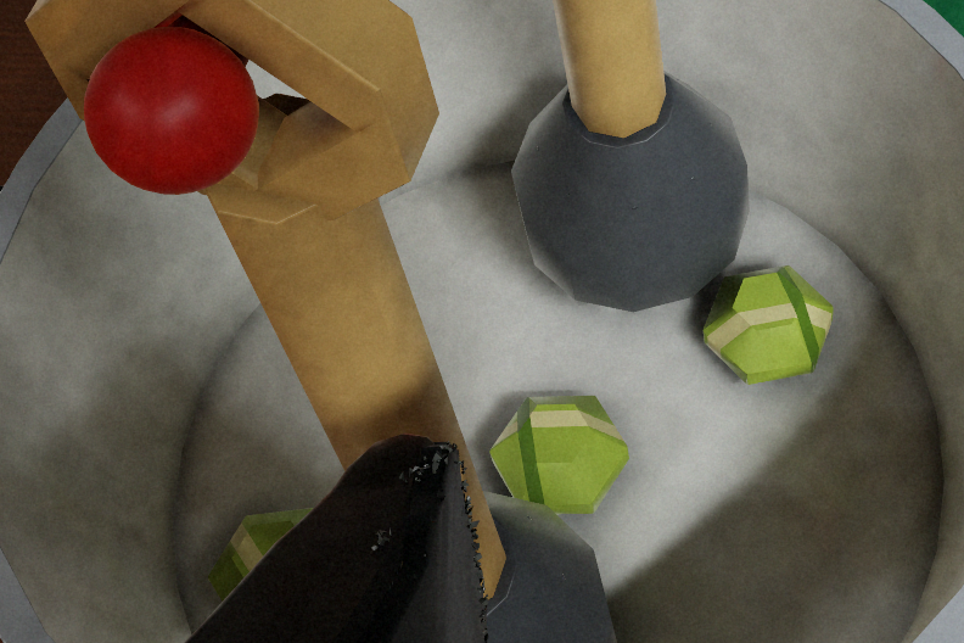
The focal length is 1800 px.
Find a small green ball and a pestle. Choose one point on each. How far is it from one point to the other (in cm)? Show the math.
Small green ball: pixel (768, 335), depth ≈ 25.7 cm
Pestle: pixel (656, 157), depth ≈ 24.4 cm
Offset across the image ≈ 2.9 cm
Depth offset = 25.7 - 24.4 = 1.3 cm
Straight-line distance = √(offset across the image² + depth offset²) = √(2.9² + 1.3²) = 3.2 cm
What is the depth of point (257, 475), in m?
0.260
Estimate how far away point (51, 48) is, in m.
0.129
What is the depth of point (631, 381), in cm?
26.6
